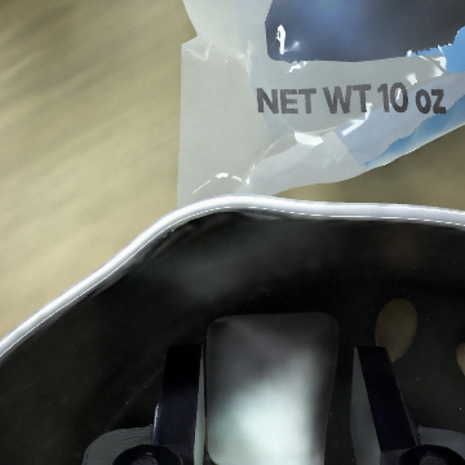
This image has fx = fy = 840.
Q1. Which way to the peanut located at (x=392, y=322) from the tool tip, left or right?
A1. Right

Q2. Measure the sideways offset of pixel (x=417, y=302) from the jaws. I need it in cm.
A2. 3.3 cm to the right

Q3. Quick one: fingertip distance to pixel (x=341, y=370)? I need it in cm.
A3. 2.2 cm

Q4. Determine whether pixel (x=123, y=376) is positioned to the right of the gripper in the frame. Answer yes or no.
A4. No

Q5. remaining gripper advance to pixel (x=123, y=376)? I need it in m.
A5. 0.013 m

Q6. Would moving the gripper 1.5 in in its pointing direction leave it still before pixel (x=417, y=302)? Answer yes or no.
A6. No

